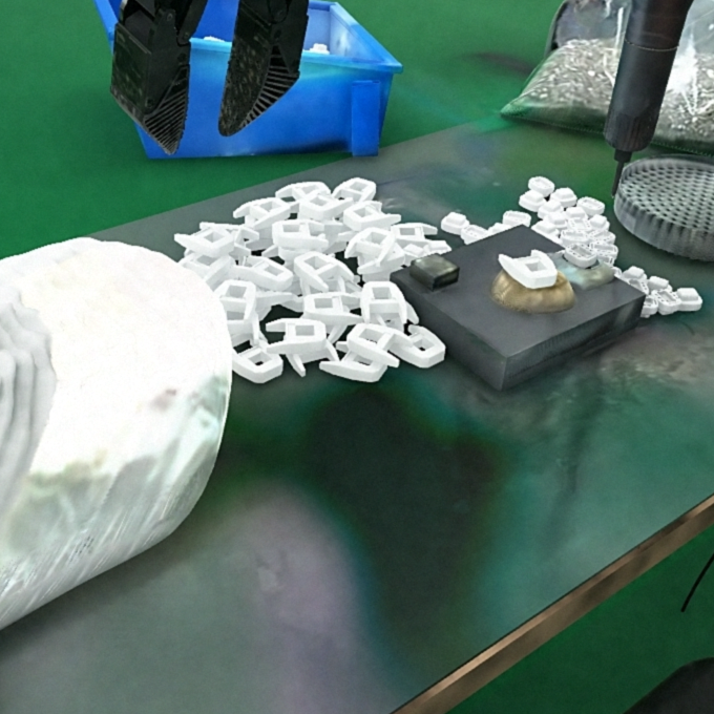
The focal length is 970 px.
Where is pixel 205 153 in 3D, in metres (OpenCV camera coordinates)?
(-0.104, -0.140, 0.671)

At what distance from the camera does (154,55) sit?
1.442 feet

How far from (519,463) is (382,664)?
0.13 m

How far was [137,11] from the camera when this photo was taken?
446 millimetres

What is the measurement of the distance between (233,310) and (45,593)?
0.19 metres

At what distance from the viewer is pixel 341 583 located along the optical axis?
37.6 centimetres

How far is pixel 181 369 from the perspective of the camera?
1.183 ft

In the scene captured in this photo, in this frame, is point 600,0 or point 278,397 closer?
point 278,397

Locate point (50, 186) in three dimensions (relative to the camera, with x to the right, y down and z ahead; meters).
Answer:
(-0.198, -0.110, 0.627)

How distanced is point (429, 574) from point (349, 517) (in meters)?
0.04

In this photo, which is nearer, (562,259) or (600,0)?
(562,259)

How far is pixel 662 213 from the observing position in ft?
2.00

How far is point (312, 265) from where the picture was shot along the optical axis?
534mm

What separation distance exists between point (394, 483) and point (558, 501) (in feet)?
0.23

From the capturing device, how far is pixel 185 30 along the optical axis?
0.44 metres

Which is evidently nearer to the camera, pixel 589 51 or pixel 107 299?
pixel 107 299

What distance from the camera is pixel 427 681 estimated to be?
342 millimetres
